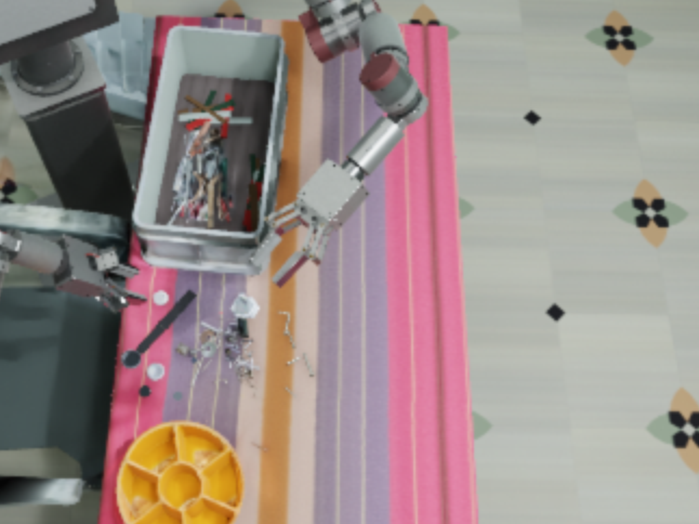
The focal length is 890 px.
What depth does the camera see the dark grey wristwatch @ <163, 325> at?
[A] 5.3 feet
[B] 10.5 feet
A

Point <539, 5> closer than 4 feet to the lens?
[A] No
[B] Yes
A

Is the distance from the camera to point <607, 89> smaller than the distance from the camera to the grey plastic bin @ <228, 92>?
[A] Yes
[B] No
B

Now determine: the orange divided tray @ <187, 512> or point <680, 425>, which is farther from the camera?
[A] point <680, 425>
[B] the orange divided tray @ <187, 512>
A

Assess if point <187, 323> is at a larger distance from the camera than point <425, 20>.
[A] No
[B] Yes
A

